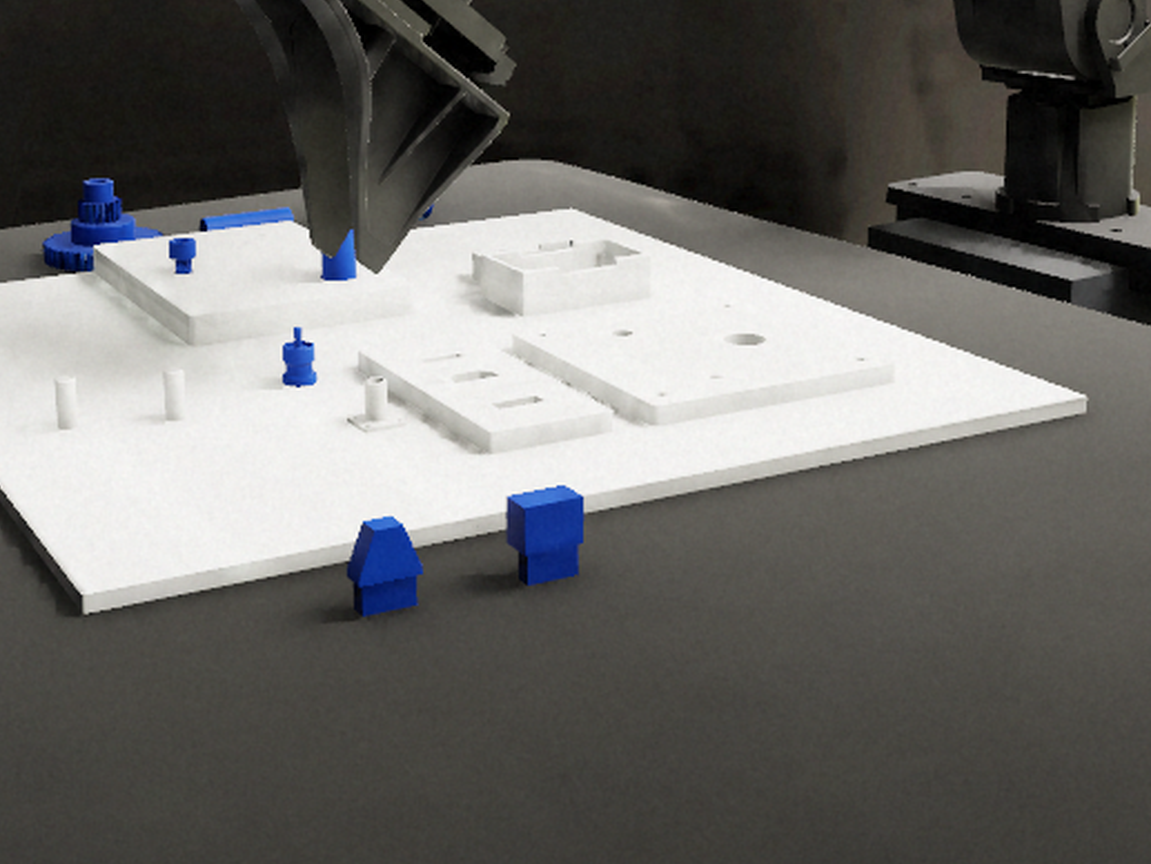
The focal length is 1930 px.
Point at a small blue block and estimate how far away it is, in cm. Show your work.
Position in the image: (544, 546)
Edge pixels: (544, 487), (544, 580)
Size in pixels = 580 - 487 = 93 px
True size ~ 2.8 cm
Distance = focal length * true size / size in pixels = 1930 * 2.8 / 93 = 58.1 cm
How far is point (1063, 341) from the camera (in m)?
0.81
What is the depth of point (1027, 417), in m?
0.71
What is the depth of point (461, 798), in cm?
45.9
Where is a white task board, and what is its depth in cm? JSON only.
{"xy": [473, 361], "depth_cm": 75.6}
